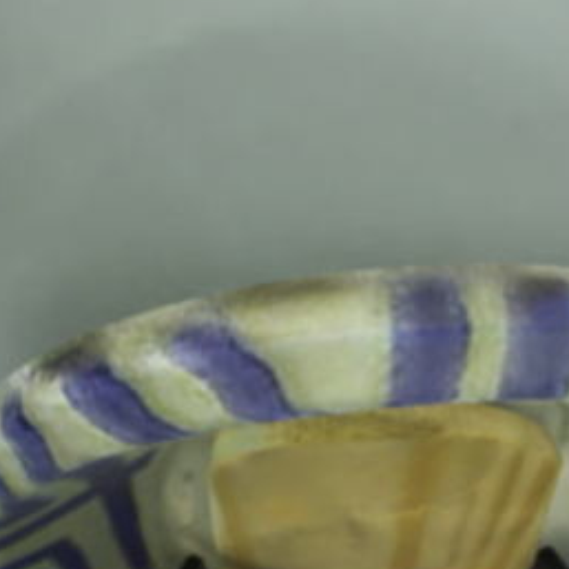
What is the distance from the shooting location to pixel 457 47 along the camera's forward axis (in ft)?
0.184

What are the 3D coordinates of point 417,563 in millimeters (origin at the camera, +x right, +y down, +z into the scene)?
(25, 56, 87)

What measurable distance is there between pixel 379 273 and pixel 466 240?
40 mm

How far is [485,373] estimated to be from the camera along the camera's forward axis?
32mm

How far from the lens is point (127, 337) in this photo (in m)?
0.037

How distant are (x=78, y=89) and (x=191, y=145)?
1.9cm

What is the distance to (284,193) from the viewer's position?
6.8 centimetres

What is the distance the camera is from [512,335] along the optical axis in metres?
0.031

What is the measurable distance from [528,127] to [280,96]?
0.112ft

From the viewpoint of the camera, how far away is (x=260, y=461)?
7.6 centimetres

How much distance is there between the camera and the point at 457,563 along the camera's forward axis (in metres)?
0.086

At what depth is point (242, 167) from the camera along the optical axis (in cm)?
6.7

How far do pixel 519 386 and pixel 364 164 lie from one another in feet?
0.134

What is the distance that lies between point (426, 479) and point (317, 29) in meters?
0.069

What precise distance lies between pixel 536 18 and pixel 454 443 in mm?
62

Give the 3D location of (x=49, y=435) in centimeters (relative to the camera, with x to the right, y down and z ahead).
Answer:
(-2.1, 1.4, 4.0)

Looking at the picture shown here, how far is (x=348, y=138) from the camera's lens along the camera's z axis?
64mm

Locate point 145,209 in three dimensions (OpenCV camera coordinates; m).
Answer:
(-0.021, -0.011, 0.072)
